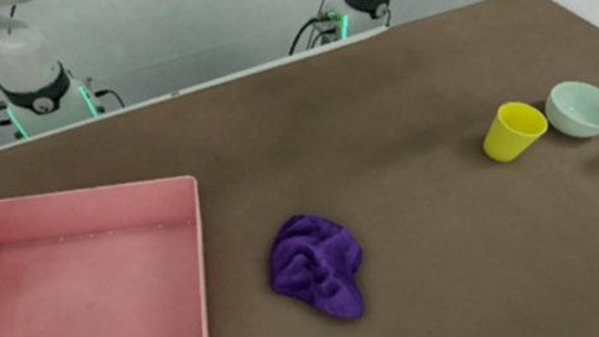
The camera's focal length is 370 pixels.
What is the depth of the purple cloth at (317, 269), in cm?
49.9
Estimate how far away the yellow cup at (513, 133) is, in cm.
60.8
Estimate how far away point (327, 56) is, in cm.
83.2
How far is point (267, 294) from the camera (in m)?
0.521
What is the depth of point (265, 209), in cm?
60.0
